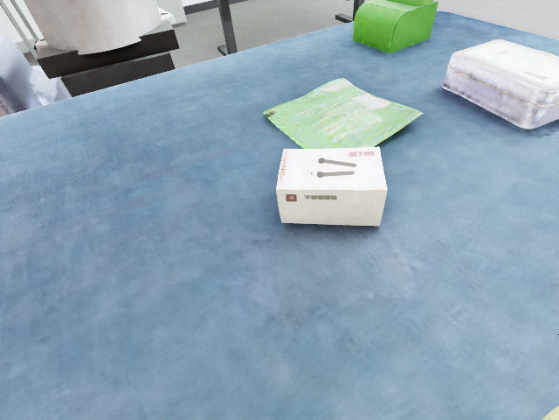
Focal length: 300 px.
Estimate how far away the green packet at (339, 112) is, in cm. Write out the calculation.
Real span ≈ 12.4 cm
Edges: (265, 115), (418, 110)
Span in the image = √((418 − 265)² + (115 − 110)²) = 153 px
Depth = focal length × real span / span in the image = 300 × 12.4 / 153 = 24.3 cm
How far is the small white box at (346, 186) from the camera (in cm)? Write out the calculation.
Real span ≈ 5.7 cm
Edges: (277, 186), (386, 186)
Span in the image = 386 − 277 = 109 px
Depth = focal length × real span / span in the image = 300 × 5.7 / 109 = 15.7 cm
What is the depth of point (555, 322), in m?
0.13
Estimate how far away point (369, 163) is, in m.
0.17
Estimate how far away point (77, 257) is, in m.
0.18
